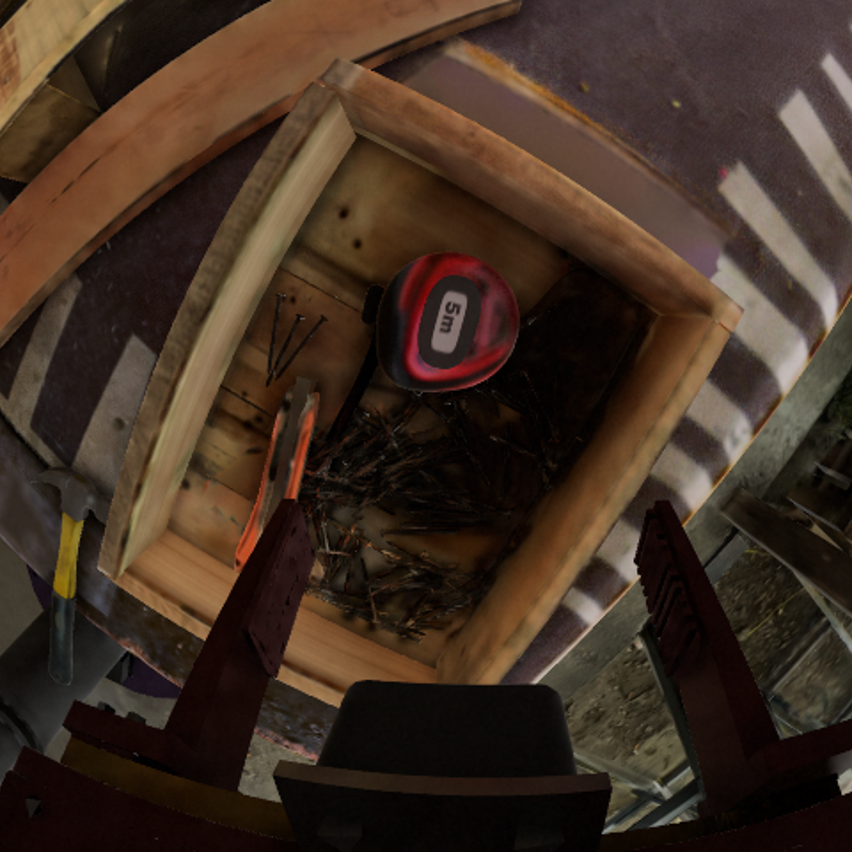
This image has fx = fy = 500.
Input: Would a move to the left bring the gripper in line with the red black tape measure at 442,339?
Output: Yes
Input: Would a move to the left bring the gripper in line with the long wood plank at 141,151?
Output: Yes
Input: Would a move to the left bring the gripper in line with the spot at 86,366?
Output: Yes
Input: Would a move to the left bring the gripper in line with the spot at 125,433?
Output: Yes
Input: Would a move to the left bring the gripper in line with the spot at 709,18?
Output: No
Input: How far away from the viewer does the long wood plank sit? Roughly is fine. Write numbers in words.
Output: Twenty-five centimetres
